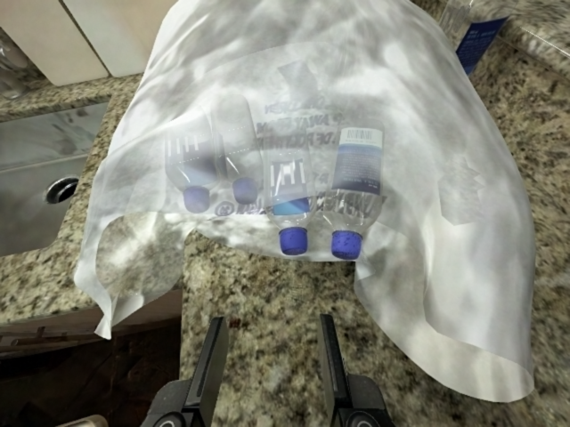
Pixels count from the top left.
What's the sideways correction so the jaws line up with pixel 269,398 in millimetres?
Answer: 8 mm left
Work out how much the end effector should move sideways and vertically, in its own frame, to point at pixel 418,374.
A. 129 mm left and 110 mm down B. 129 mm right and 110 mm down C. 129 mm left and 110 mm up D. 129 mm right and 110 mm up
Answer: B
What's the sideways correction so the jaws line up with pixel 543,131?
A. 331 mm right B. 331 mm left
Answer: A
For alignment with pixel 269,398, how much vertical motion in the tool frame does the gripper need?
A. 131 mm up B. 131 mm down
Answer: B
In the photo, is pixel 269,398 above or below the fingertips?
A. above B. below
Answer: B
